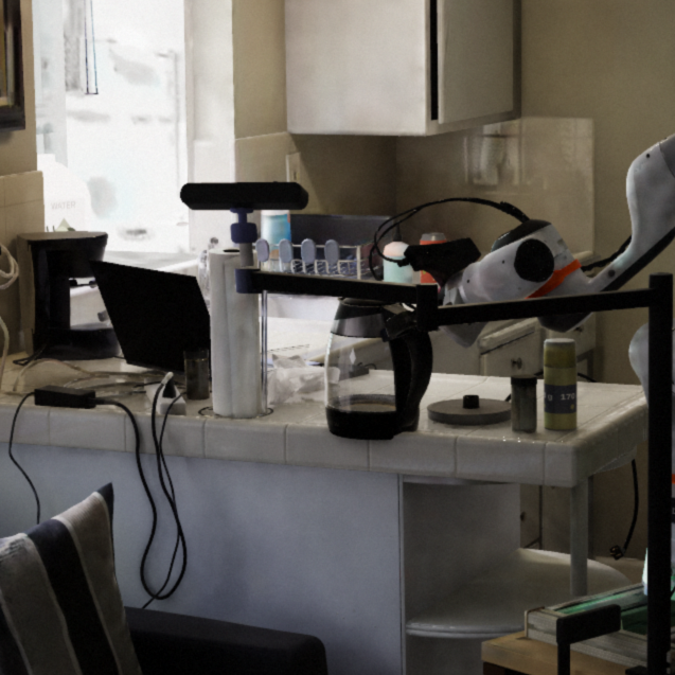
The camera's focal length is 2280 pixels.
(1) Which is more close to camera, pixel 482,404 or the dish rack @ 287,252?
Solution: pixel 482,404
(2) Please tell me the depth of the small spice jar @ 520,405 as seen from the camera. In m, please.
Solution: 3.74
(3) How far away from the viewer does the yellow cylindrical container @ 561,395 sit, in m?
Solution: 3.75
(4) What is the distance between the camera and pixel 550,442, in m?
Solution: 3.65
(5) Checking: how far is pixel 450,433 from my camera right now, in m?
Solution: 3.76
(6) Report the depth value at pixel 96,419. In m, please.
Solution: 3.98
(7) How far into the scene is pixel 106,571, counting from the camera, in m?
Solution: 3.71
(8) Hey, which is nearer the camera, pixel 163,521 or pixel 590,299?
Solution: pixel 590,299
